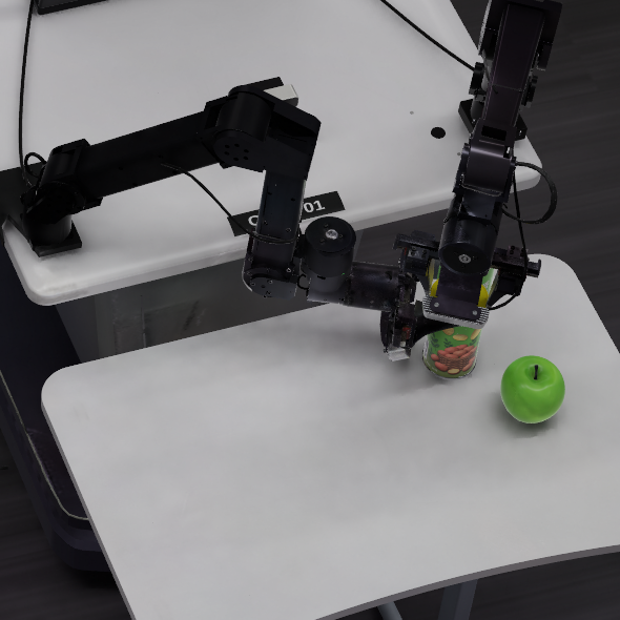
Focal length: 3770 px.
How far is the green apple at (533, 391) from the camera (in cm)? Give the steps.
True size ≈ 8.2 cm
Endpoints: (522, 357), (543, 420)
Size in pixels = √((543 − 522)² + (420 − 357)²) = 66 px
Depth = focal length × true size / size in pixels = 3770 × 8.2 / 66 = 468.4 cm
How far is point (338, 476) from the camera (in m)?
4.59
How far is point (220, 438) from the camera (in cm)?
461.2
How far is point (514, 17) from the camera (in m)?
4.39
